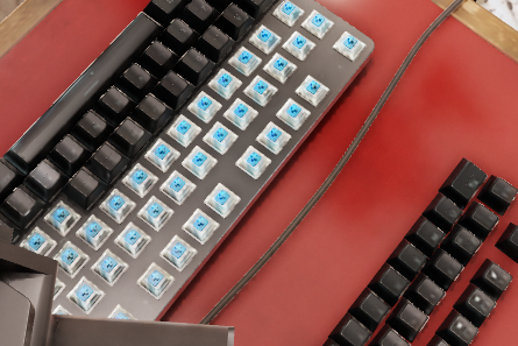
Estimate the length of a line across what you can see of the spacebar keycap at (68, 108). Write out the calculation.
Real size ~ 11.5 cm
Edge pixels: (15, 165), (152, 19)
Apparent size = sqrt((152 - 15)**2 + (165 - 19)**2) = 200 px
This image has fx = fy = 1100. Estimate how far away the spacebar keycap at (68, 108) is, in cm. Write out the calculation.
Depth = focal length * real size / apparent size = 1100 * 11.5 / 200 = 63.2 cm
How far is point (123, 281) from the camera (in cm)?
58.5
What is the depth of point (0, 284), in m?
0.319
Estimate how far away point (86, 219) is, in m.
0.600
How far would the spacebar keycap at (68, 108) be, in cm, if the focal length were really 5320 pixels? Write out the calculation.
Depth = focal length * real size / apparent size = 5320 * 11.5 / 200 = 305.9 cm
